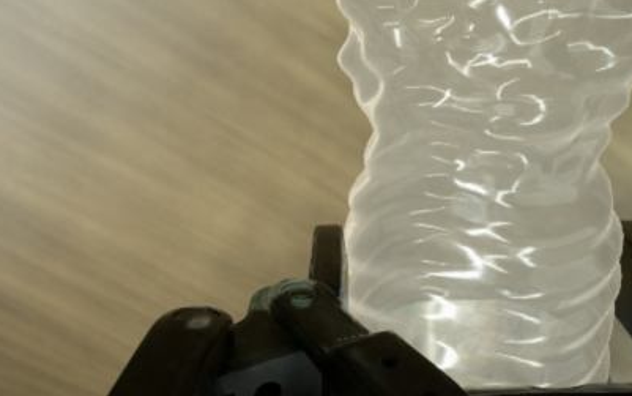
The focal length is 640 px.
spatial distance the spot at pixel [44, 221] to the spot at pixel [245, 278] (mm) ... 61
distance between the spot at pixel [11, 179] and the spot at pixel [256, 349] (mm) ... 112
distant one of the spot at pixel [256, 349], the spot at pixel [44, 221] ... spot at pixel [44, 221]
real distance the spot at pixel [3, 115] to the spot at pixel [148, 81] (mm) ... 42
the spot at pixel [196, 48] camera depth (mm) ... 176
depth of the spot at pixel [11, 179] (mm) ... 192
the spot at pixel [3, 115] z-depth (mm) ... 186
